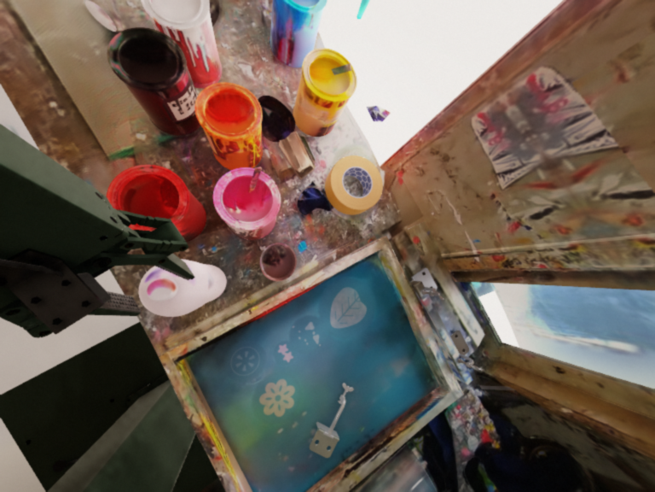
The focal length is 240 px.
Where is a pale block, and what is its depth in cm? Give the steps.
Location: (305, 166)
Endpoints: (287, 137), (308, 173)
Size in the image = √((308 − 287)² + (173 − 137)²) = 42 px
Actual size ≈ 10.0 cm
Distance from the camera = focal length × actual size / size in the image = 240 × 10.0 / 42 = 57.1 cm
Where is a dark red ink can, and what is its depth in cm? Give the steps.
Location: (166, 75)
Endpoints: (135, 98), (185, 59)
Size in the image = √((185 − 135)² + (98 − 59)²) = 63 px
Actual size ≈ 11.4 cm
Distance from the camera = focal length × actual size / size in the image = 240 × 11.4 / 63 = 43.4 cm
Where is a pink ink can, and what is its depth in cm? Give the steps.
Location: (234, 198)
Endpoints: (223, 176), (273, 226)
Size in the image = √((273 − 223)² + (226 − 176)²) = 71 px
Actual size ≈ 14.0 cm
Distance from the camera = focal length × actual size / size in the image = 240 × 14.0 / 71 = 47.3 cm
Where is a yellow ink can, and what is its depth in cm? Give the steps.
Location: (331, 92)
Endpoints: (298, 87), (349, 98)
Size in the image = √((349 − 298)² + (98 − 87)²) = 52 px
Actual size ≈ 11.4 cm
Distance from the camera = focal length × actual size / size in the image = 240 × 11.4 / 52 = 52.6 cm
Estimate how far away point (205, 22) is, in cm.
44.3
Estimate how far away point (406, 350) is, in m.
0.615
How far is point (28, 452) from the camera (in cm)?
62.5
